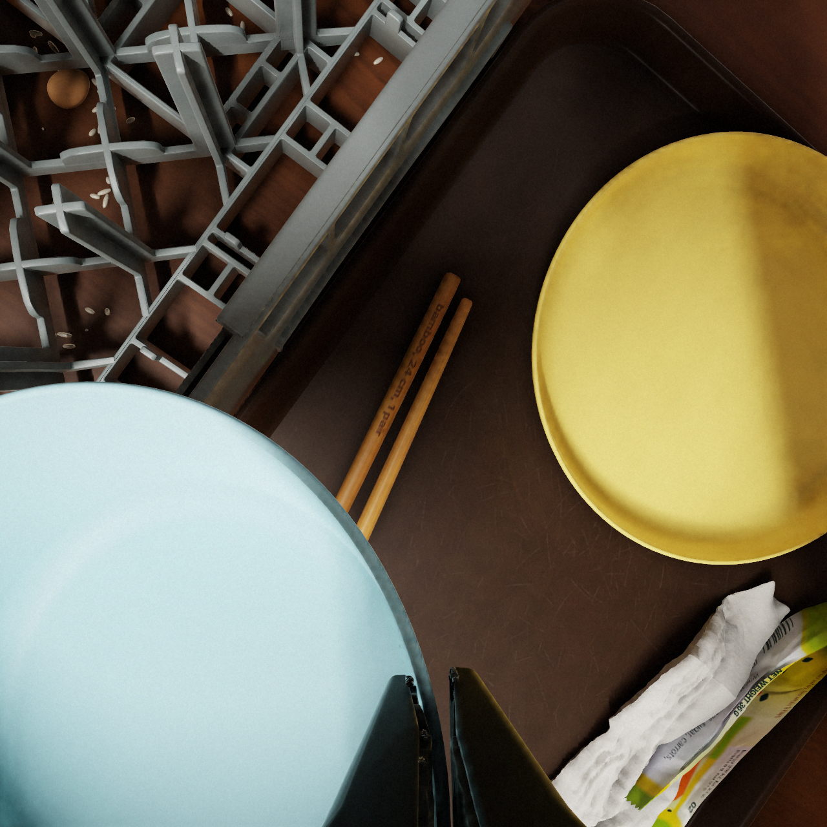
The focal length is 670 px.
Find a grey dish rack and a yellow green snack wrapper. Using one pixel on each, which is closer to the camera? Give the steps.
Grey dish rack: pixel (316, 240), depth ≈ 18.4 cm
Yellow green snack wrapper: pixel (706, 747), depth ≈ 29.2 cm
Comparison: 18.4 < 29.2
Closer: grey dish rack
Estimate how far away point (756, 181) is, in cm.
30.3
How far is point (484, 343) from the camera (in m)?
0.292
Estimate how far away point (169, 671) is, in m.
0.139
